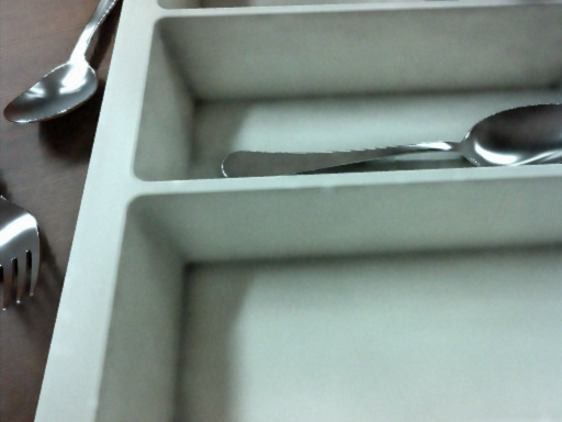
Can you tell how far the surface at (156, 279) is from the camera? (in cm) No need to be exact. Say it as you would aloud.
Fifteen centimetres
From the camera, how far is the surface at (181, 342)? (in cm) No need to be exact. Say it as you would aloud.
Seventeen centimetres
Is the surface at (339, 344) or the surface at (158, 415) the nearer one?
The surface at (158, 415)
The surface at (539, 339) is how far from the camera? (in cm) No need to be exact. Say it as you would aloud.
Seventeen centimetres
how far away is the surface at (279, 301) from the camera in this shot
(in cm) No need to be exact. Say it as you would aloud.
Seventeen centimetres
Give me the range from the camera to the surface at (390, 417). (in cm) No need to be exact. Say it as you would aloud.
Fifteen centimetres
